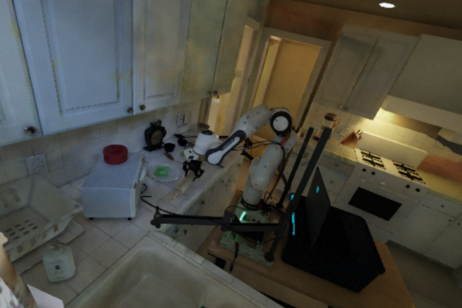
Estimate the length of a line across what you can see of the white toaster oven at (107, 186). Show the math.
True size ~ 31.0 cm
Edge pixels: (81, 186), (142, 186)
Size in the image = 142 - 81 = 61 px
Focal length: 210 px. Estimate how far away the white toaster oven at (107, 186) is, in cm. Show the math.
Depth = focal length * true size / size in the image = 210 * 31.0 / 61 = 106.7 cm
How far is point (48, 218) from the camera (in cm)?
95.0
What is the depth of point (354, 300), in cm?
106.0
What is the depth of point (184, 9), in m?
1.072
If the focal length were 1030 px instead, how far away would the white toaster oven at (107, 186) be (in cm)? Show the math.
Depth = focal length * true size / size in the image = 1030 * 31.0 / 61 = 523.4 cm
